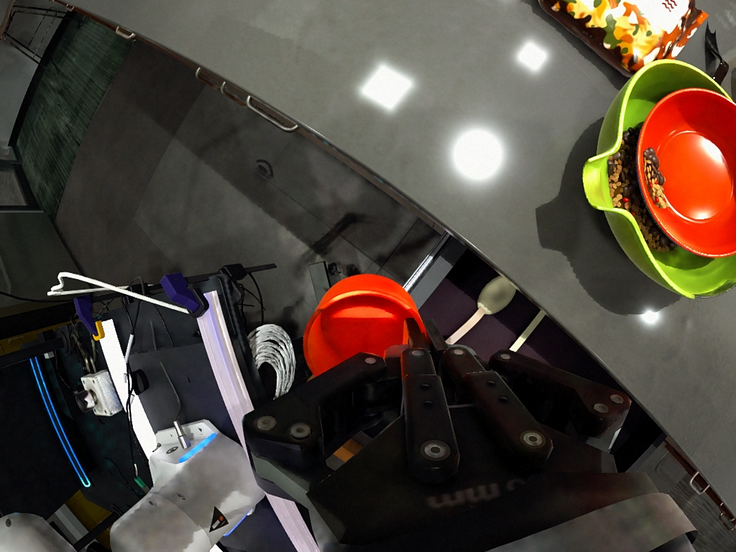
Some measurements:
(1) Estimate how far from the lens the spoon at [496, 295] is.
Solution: 375 millimetres from the camera.
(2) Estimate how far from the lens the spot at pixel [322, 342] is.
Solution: 178 millimetres from the camera.
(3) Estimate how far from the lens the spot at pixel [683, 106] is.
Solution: 161 millimetres from the camera.
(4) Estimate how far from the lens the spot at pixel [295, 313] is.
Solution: 1295 millimetres from the camera.
